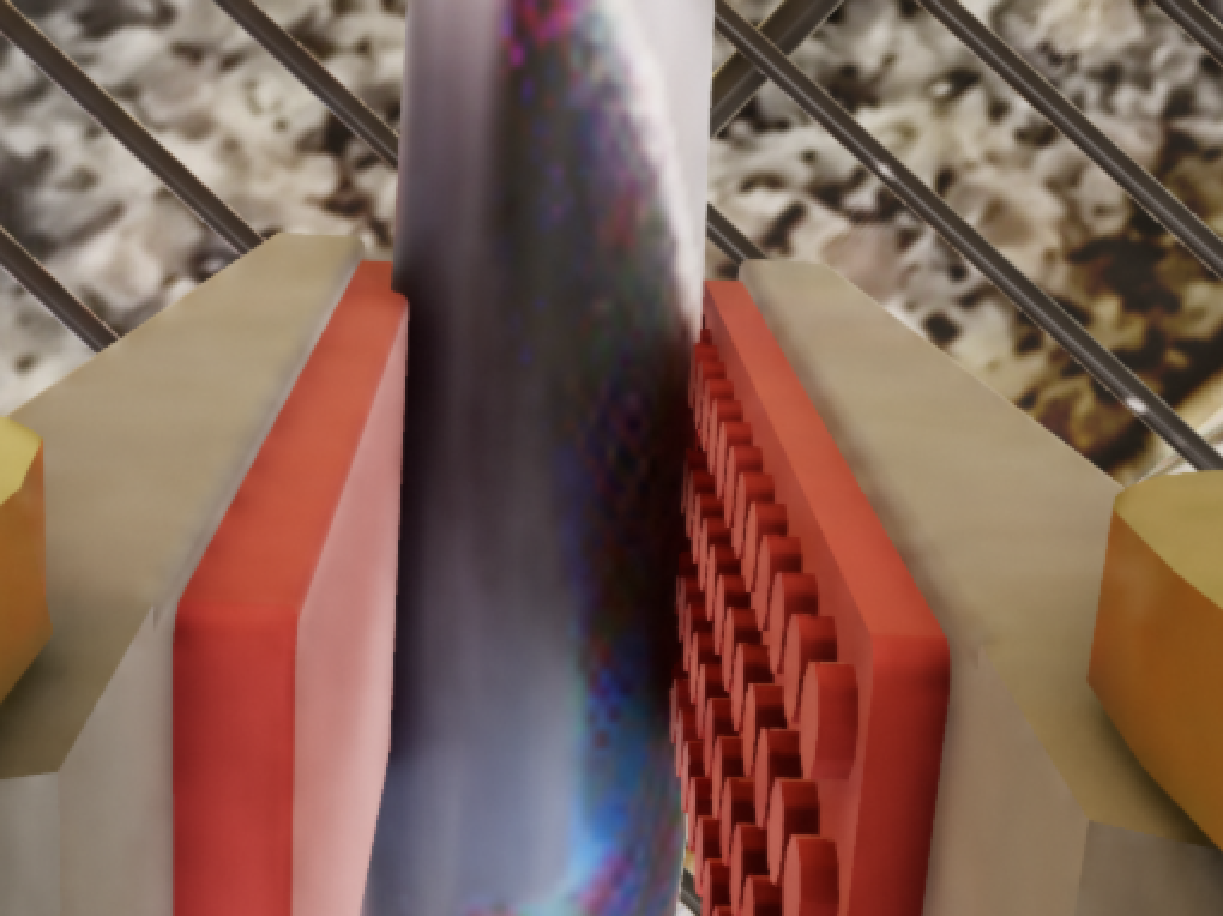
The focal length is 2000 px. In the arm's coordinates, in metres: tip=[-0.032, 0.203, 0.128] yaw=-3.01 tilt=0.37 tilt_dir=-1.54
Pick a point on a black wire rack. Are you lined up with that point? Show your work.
Black wire rack: at (785, 20)
Where the gripper would land: (469, 606)
Gap right in the picture ≈ 0.036 m
Gap up in the picture ≈ 0.074 m
Picture right, in the arm's axes = (cos(yaw), sin(yaw)) = (cos(-3.01), sin(-3.01)) = (-0.991, -0.131)
Picture up, in the arm's axes = (-sin(yaw), cos(yaw)) = (0.131, -0.991)
Move = gap right × picture right + gap up × picture up = 0.036 × (-0.991, -0.131) + 0.074 × (0.131, -0.991) = (-0.026, -0.078) m
Goal = tip + move = (-0.032, 0.203) + (-0.026, -0.078) = (-0.058, 0.125) m
Length of the move = √((-0.026)² + (-0.078)²) = 0.082 m
Lined up (within 0.02 m)? 0.082 ≥ 0.02, so no
